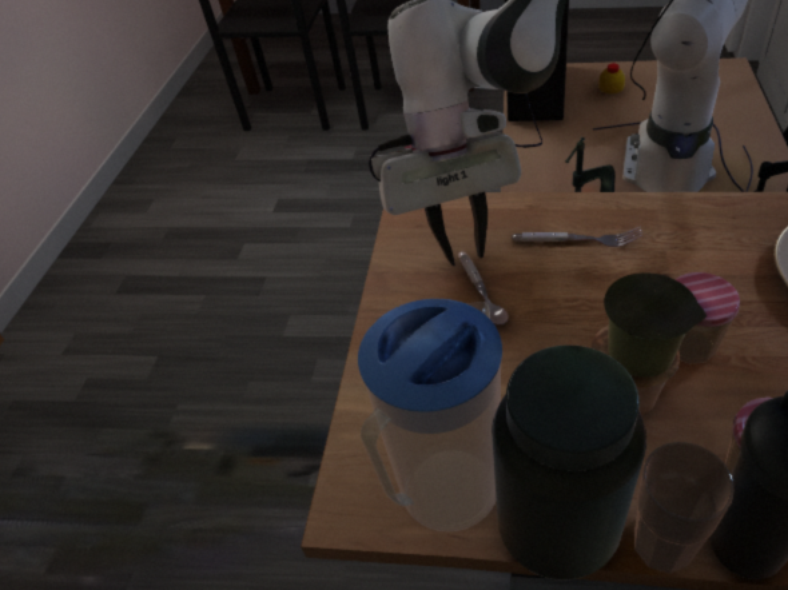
From the lens, the clear glass at <703, 490> is about 62.7 cm away.
The width across the clear glass at <703, 490> works out to 7.6 cm.
In this image, the depth of the pitcher at <444, 441> is roughly 55.2 cm.
